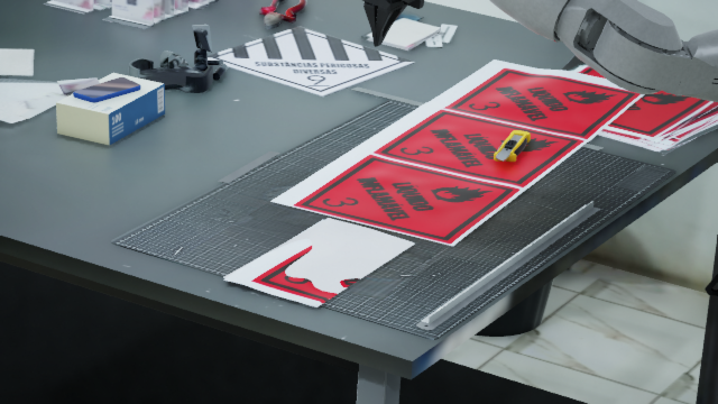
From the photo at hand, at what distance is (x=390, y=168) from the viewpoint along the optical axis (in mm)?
4185

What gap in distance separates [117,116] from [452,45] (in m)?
0.923

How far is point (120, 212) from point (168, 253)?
0.188 metres

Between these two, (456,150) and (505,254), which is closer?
(505,254)

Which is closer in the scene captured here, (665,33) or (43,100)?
(665,33)

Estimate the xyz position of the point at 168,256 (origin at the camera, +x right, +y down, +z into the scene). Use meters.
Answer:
(-0.303, 0.087, 3.769)

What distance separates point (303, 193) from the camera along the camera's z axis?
4051 millimetres

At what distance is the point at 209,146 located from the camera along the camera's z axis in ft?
13.940

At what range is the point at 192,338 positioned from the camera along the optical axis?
538.2 centimetres

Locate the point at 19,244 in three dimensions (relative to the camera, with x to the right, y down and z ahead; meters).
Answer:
(-0.544, 0.067, 3.797)

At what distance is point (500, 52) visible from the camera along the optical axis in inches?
191.50

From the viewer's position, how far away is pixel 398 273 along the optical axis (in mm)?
3761

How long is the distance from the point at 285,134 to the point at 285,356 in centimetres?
109.8

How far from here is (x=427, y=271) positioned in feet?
12.390

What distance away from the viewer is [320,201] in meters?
4.024

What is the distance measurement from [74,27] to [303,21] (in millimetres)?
483

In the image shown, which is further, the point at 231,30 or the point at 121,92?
the point at 231,30
